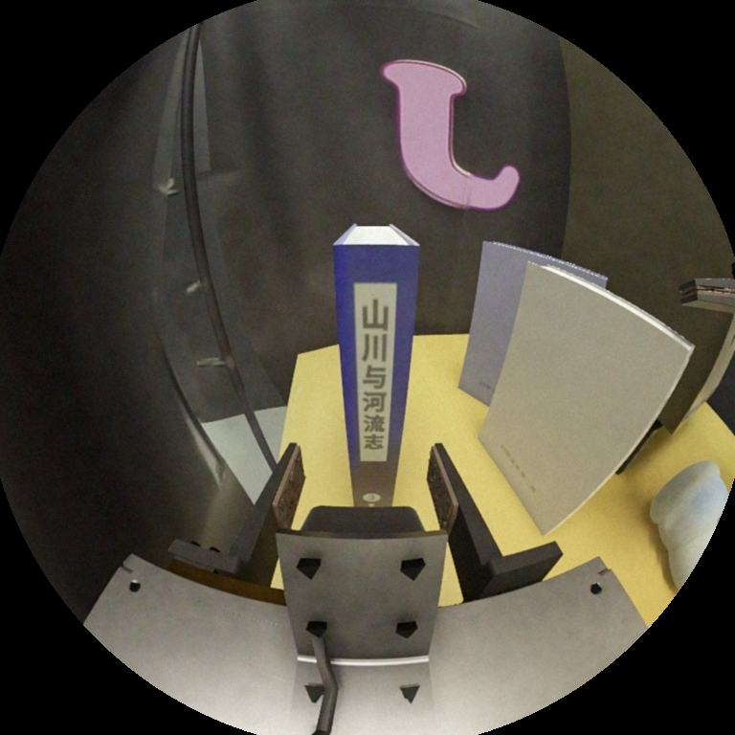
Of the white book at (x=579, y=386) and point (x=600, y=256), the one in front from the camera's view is the white book at (x=579, y=386).
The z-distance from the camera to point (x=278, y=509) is 92 millimeters.
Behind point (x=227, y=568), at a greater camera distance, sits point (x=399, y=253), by 48 millimeters.
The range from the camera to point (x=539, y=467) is 228 millimeters.
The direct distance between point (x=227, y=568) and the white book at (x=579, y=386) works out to 256 millimeters.
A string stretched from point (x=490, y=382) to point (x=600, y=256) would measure 275 millimeters.
